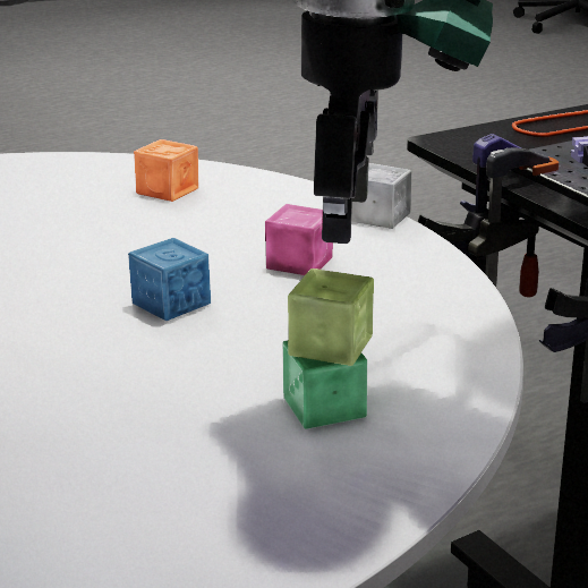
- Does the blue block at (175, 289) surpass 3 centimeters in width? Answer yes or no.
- yes
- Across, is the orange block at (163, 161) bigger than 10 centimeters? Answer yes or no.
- no
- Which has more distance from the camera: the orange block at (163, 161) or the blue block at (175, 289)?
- Measured from the camera, the farther of the blue block at (175, 289) and the orange block at (163, 161) is the orange block.
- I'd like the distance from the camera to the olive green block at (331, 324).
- The camera is separated from the olive green block at (331, 324) by 91.0 centimeters.
